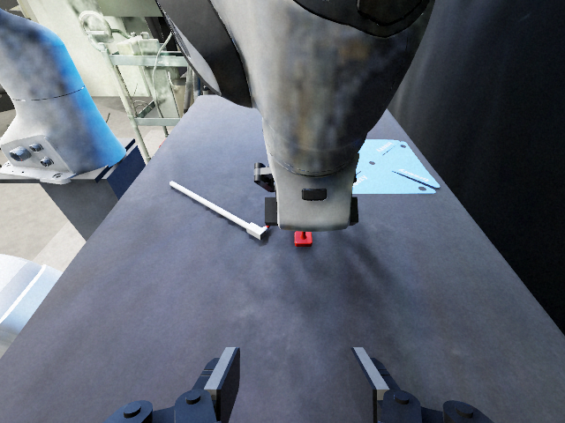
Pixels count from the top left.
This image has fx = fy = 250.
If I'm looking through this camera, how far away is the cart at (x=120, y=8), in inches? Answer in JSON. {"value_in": 52.4}
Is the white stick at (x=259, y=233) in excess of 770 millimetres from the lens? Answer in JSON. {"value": false}
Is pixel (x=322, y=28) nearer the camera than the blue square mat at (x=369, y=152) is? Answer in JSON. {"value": true}
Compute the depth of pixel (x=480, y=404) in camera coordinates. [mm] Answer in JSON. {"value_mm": 231}
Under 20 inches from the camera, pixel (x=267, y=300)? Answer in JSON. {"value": true}
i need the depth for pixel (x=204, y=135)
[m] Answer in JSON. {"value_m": 0.644}
